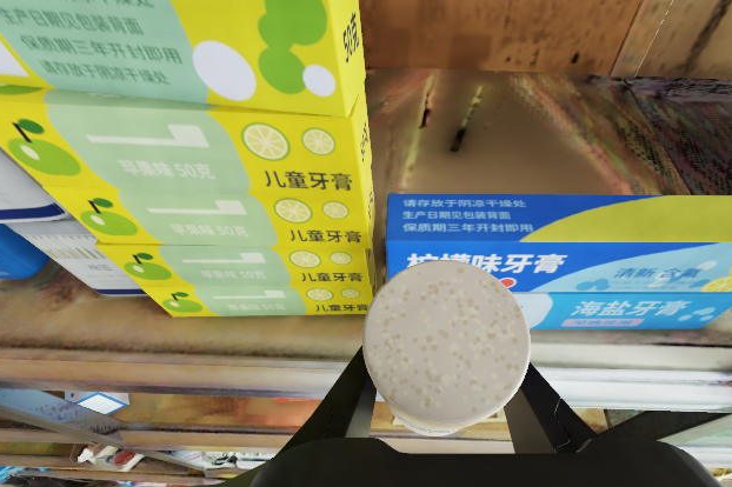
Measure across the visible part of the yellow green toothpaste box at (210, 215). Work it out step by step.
Real size ≈ 14.8 cm
Edges: (80, 222), (375, 208)
Size in pixels = √((375 − 80)² + (222 − 208)²) = 295 px
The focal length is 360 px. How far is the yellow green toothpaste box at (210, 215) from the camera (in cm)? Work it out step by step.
Distance = focal length × real size ÷ size in pixels = 360 × 14.8 ÷ 295 = 18.1 cm
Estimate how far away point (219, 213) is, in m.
0.18
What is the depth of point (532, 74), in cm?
47.9
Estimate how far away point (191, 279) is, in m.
0.22
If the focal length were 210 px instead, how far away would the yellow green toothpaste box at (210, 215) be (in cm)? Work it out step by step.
Distance = focal length × real size ÷ size in pixels = 210 × 14.8 ÷ 295 = 10.5 cm
